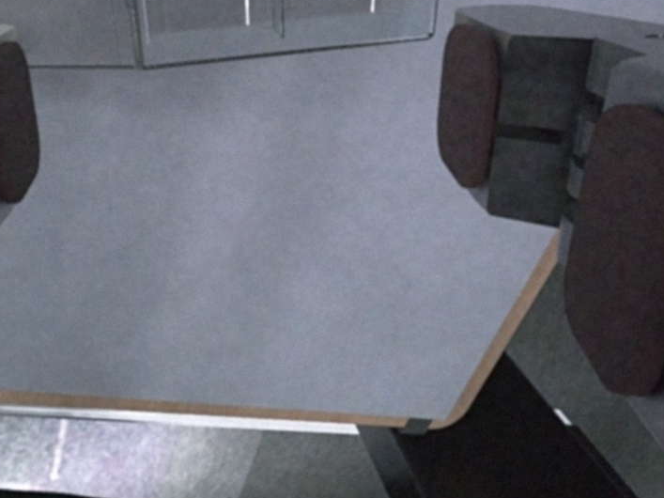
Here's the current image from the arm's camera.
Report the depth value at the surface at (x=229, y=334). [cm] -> It's about 38.4cm away.
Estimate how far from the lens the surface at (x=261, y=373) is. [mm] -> Roughly 410mm.
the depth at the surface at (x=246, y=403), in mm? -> Estimated at 421mm.
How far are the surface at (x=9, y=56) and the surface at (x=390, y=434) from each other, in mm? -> Around 545mm, point to point.
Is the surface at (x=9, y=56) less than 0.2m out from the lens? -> yes
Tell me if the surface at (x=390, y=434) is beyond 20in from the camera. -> yes
